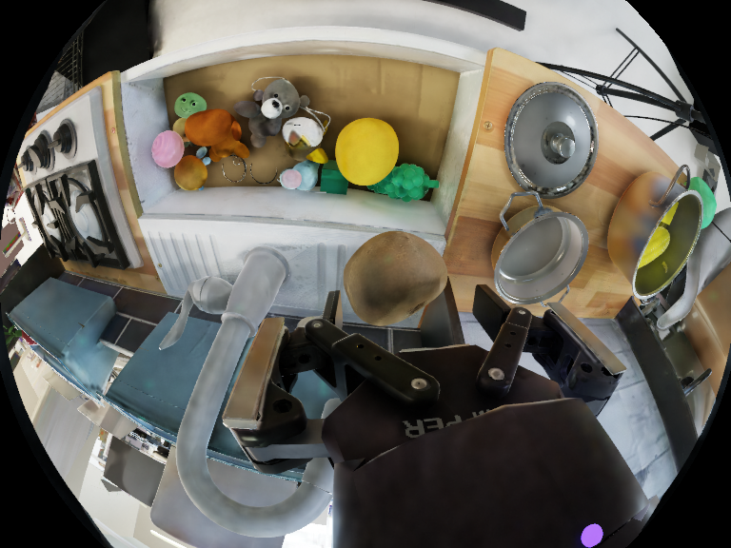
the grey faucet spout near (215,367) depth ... 14 cm
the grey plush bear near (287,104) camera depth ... 20 cm
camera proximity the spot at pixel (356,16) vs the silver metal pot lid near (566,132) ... the silver metal pot lid near (566,132)
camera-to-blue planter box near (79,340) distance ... 16 cm
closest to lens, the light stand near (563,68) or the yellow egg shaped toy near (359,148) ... the yellow egg shaped toy
